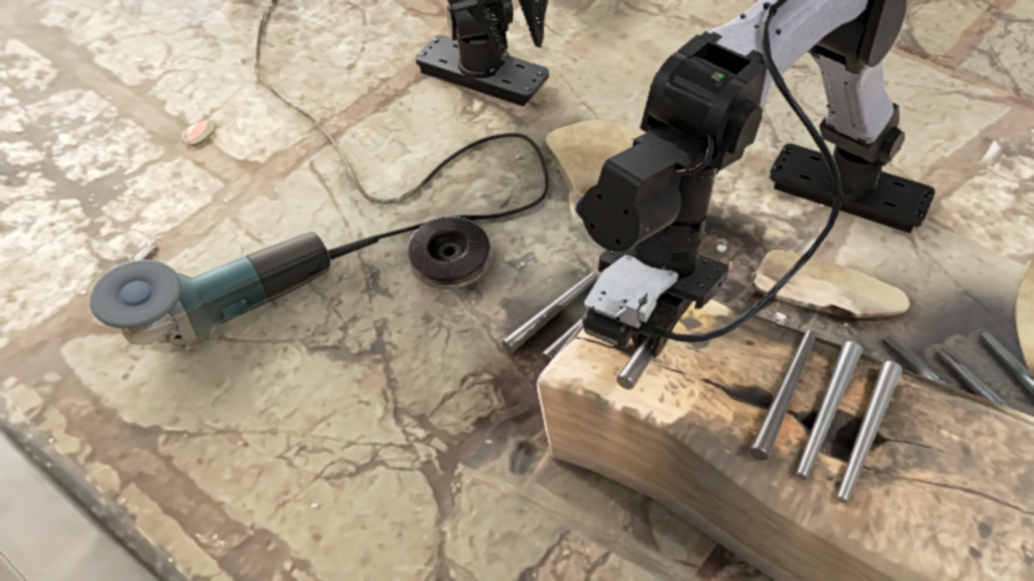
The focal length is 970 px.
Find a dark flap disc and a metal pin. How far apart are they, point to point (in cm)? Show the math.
Dark flap disc: at (466, 261), depth ~ 120.5 cm
Metal pin: at (890, 343), depth ~ 110.9 cm
Difference across the image ~ 49.9 cm
Depth difference = 120.5 - 110.9 = 9.6 cm
Straight-line distance = sqrt(difference across the image**2 + depth difference**2) = sqrt(49.9**2 + 9.6**2) = 50.8 cm
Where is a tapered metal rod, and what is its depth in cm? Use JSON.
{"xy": [644, 358], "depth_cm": 90.2}
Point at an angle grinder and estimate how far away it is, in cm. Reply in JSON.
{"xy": [276, 272], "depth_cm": 117.0}
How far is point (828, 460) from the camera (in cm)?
87.0
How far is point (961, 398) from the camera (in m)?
0.902
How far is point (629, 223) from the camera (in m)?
0.747
